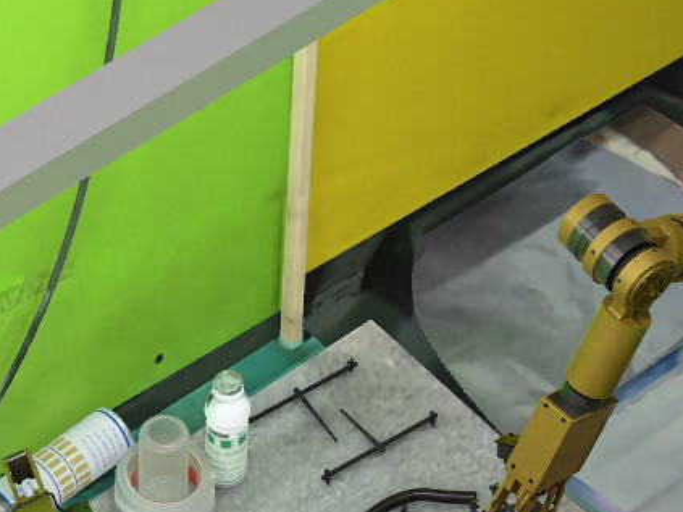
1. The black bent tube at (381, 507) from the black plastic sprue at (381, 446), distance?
0.3 feet
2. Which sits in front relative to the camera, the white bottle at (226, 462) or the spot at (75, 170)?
the spot at (75, 170)
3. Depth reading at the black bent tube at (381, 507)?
13.1 feet
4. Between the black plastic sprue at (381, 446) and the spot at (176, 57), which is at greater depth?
the black plastic sprue at (381, 446)
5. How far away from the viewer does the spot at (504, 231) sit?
14.8 feet
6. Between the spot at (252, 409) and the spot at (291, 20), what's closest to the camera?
the spot at (291, 20)
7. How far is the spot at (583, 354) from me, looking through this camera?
11.6 feet
